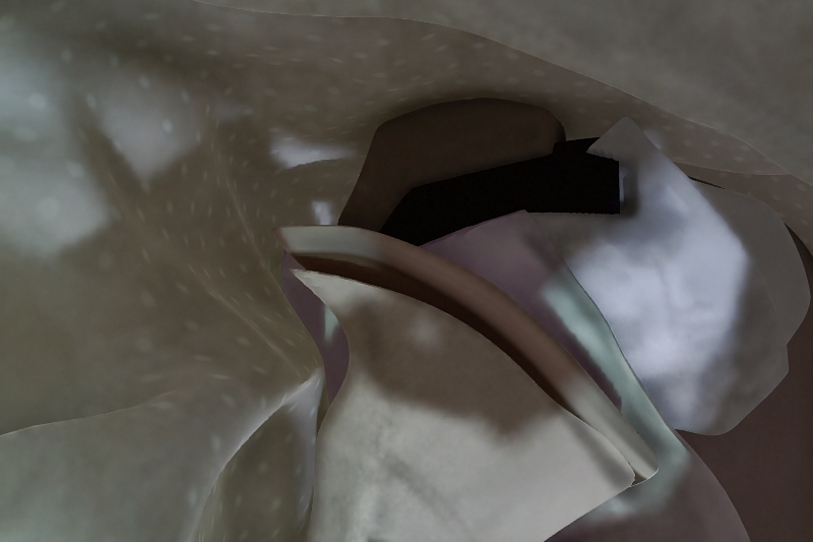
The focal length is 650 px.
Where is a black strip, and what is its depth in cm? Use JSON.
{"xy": [556, 181], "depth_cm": 29.8}
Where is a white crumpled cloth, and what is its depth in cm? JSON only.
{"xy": [698, 267], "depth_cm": 27.4}
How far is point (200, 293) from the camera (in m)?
0.202
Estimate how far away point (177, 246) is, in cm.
21.8
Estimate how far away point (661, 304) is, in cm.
27.8
